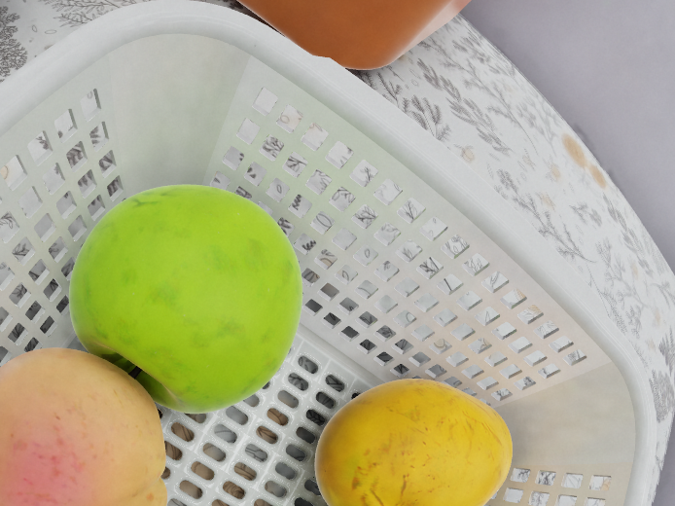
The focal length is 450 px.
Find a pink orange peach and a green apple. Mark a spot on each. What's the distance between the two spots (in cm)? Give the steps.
Pink orange peach: at (90, 502), depth ≈ 9.4 cm
Green apple: at (179, 320), depth ≈ 11.3 cm
Difference in the image plane ≈ 5.0 cm
Depth difference = 11.3 - 9.4 = 1.9 cm
Total distance = √(difference in the image plane² + depth difference²) = √(5.0² + 1.9²) = 5.3 cm
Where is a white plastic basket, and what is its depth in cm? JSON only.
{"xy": [176, 122], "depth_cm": 14.9}
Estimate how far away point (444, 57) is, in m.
0.35
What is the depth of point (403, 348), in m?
0.24
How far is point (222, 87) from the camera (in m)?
0.14
